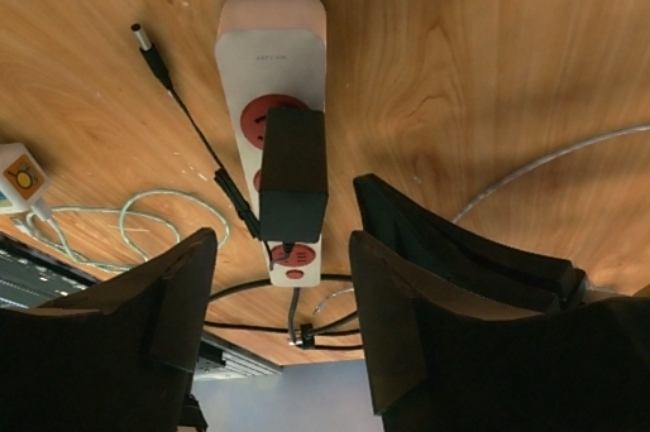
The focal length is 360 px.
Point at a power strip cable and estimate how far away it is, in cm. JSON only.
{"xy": [234, 327], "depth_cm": 53.3}
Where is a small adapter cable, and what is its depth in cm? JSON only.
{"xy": [223, 180], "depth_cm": 22.2}
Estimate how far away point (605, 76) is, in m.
0.19
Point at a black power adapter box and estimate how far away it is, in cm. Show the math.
Pixel: (282, 210)
Edge pixels: (293, 108), (293, 246)
Apparent span = 246 - 108 = 138 px
Real span ≈ 5.9 cm
Distance = focal length × real span / apparent span = 360 × 5.9 / 138 = 15.4 cm
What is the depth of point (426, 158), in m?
0.24
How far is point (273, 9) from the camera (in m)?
0.15
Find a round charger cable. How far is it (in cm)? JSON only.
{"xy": [463, 211], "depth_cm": 28.5}
